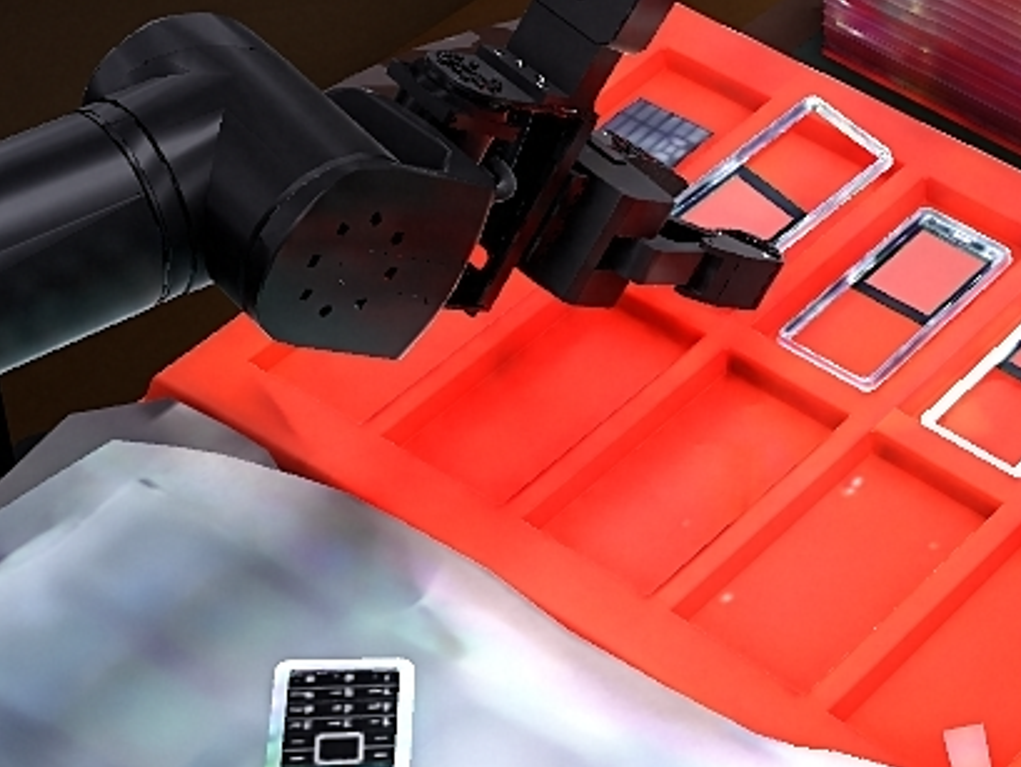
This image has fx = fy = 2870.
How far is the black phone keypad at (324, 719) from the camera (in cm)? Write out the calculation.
Actual size ≈ 4.5 cm
Edge pixels: (284, 719), (396, 719)
Apparent size = 396 − 284 = 112 px
Distance from the camera = focal length × actual size / apparent size = 2870 × 4.5 / 112 = 115.3 cm
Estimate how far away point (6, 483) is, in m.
1.28
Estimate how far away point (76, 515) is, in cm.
124.7
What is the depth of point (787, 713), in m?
1.18
